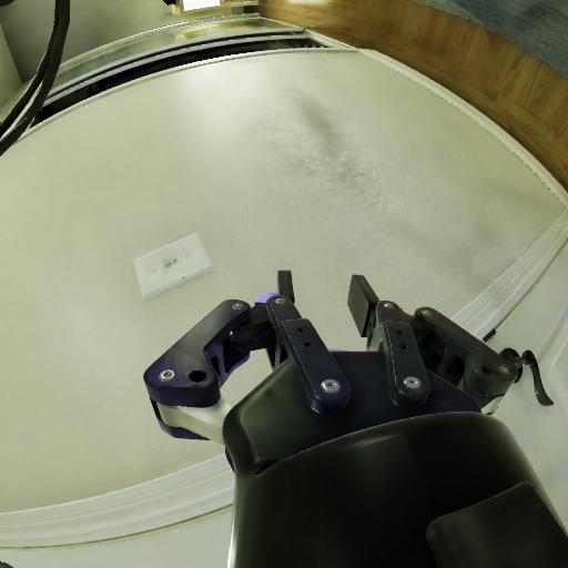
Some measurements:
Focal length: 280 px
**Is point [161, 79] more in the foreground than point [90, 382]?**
nope

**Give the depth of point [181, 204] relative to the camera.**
19.8 in

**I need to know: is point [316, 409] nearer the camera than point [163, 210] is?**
yep

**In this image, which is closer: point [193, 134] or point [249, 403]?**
point [249, 403]

